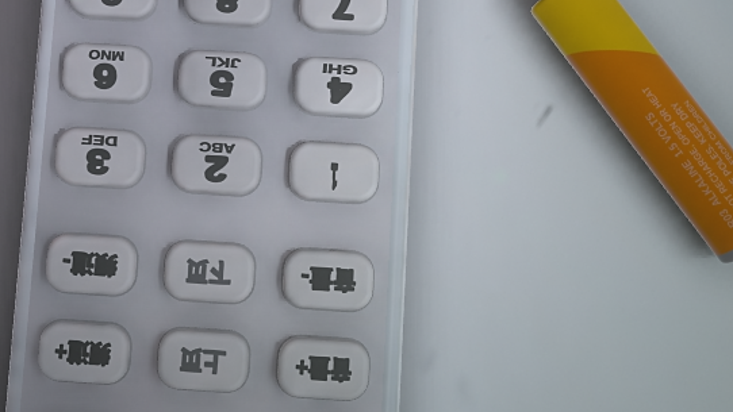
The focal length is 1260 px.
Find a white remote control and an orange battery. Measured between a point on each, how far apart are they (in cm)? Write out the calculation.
White remote control: pixel (176, 210), depth ≈ 15.5 cm
Orange battery: pixel (679, 131), depth ≈ 16.6 cm
Offset in the image plane ≈ 6.6 cm
Depth offset = 16.6 - 15.5 = 1.1 cm
Straight-line distance = sqrt(offset in the image plane^2 + depth offset^2) = sqrt(6.6^2 + 1.1^2) = 6.7 cm
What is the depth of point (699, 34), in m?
0.18
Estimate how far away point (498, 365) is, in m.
0.17
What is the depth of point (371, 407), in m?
0.15
